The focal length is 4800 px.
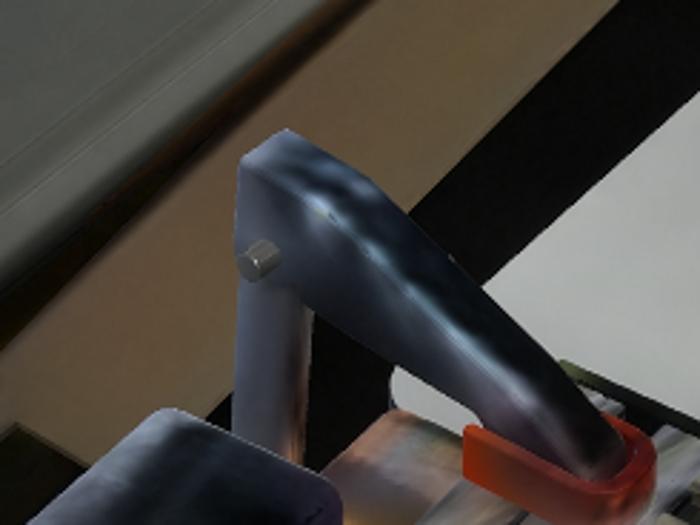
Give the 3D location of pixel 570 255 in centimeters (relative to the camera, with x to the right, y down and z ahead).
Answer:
(4.6, -0.2, 101.6)

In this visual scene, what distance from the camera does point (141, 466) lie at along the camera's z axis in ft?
2.876

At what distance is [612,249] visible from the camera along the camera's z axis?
1019 mm

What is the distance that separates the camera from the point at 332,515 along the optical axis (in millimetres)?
875

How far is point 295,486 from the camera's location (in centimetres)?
87.5

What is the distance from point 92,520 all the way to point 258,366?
0.073 meters

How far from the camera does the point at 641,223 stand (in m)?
1.026

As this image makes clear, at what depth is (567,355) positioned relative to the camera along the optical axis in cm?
98.9

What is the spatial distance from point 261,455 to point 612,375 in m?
0.126

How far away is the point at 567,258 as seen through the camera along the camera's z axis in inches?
39.98

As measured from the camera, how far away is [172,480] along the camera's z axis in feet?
2.867

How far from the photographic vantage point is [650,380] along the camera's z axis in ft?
3.229

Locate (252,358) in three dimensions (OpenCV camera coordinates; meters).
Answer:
(-0.019, 0.018, 0.925)

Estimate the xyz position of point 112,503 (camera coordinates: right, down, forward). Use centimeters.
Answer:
(-4.3, 4.4, 86.8)
